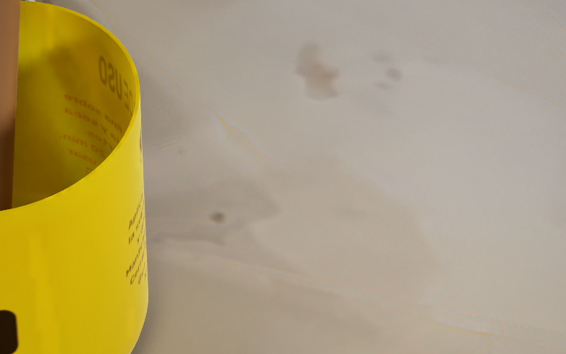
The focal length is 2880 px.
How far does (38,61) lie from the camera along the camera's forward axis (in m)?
1.011

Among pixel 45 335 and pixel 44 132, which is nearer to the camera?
pixel 45 335

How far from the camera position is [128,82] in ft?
3.216

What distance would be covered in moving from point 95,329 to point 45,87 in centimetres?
9.2

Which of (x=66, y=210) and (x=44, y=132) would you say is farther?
(x=44, y=132)

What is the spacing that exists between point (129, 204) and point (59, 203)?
43 millimetres

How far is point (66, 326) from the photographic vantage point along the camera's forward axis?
3.201 feet

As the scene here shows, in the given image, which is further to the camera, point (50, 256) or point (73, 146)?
point (73, 146)

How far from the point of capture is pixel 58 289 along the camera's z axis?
3.151ft

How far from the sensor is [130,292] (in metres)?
0.999

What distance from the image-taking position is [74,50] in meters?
1.000

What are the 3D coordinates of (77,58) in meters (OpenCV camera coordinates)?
(-0.071, -0.041, 1.002)

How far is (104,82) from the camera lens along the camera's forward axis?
1.000 meters

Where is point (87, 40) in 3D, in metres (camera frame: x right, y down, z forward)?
(-0.067, -0.047, 0.992)

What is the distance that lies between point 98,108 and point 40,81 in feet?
0.076

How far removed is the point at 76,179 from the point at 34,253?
0.110 metres

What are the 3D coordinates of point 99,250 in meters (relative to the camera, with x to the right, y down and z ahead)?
(-0.061, 0.024, 0.963)

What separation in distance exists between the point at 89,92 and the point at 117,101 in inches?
0.64

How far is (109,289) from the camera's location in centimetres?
98.2

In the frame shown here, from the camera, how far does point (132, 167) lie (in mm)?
961
